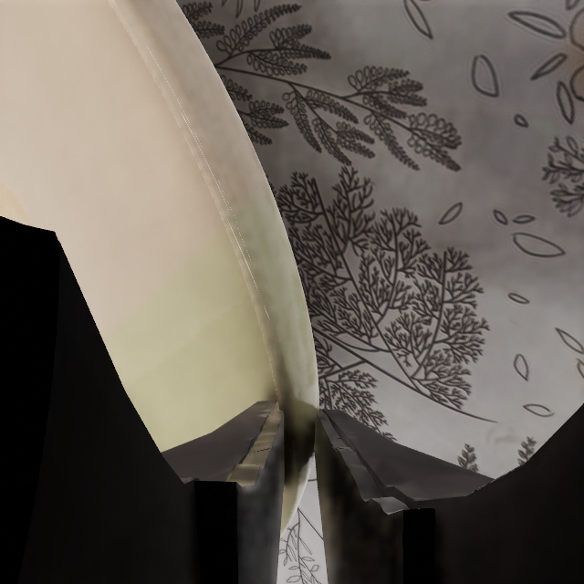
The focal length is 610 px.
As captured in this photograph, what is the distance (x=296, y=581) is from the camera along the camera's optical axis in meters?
0.245

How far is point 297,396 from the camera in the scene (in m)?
0.105

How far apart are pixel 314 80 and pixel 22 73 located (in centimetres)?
6.8

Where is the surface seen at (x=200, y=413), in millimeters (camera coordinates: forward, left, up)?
(153, 23, -30)

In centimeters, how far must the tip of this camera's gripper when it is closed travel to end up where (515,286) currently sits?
6.1

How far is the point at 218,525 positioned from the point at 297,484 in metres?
0.082

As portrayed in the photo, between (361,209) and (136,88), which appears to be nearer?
(136,88)

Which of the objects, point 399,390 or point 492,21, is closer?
point 492,21

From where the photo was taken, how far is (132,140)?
0.111 m

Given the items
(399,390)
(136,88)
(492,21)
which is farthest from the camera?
(399,390)

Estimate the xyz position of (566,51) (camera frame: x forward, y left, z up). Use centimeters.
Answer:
(12.0, -5.4, 4.7)

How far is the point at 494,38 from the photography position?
0.127 metres

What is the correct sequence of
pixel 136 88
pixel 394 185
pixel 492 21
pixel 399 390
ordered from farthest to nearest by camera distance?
pixel 399 390 > pixel 394 185 > pixel 492 21 > pixel 136 88

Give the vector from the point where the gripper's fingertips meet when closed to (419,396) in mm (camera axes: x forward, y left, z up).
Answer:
(55, -35, -10)

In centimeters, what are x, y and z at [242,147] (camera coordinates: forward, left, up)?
(9.2, 0.8, 2.2)

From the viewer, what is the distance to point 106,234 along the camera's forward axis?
14.0cm

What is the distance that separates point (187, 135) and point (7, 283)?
0.231 ft

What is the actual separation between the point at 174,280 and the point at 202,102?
0.049m

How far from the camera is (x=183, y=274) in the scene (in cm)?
12.3

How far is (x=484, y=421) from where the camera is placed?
0.539 ft

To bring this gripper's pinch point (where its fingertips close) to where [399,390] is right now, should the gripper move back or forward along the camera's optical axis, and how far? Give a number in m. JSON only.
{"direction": "forward", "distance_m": 0.058}

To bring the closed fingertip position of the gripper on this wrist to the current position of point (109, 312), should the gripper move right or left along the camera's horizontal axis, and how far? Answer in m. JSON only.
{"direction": "left", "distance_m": 0.050}

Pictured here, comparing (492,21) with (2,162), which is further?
(2,162)

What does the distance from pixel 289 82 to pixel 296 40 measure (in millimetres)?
10

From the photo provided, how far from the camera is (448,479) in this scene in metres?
0.061

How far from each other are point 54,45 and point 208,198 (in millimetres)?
44

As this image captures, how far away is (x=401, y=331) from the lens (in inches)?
6.64
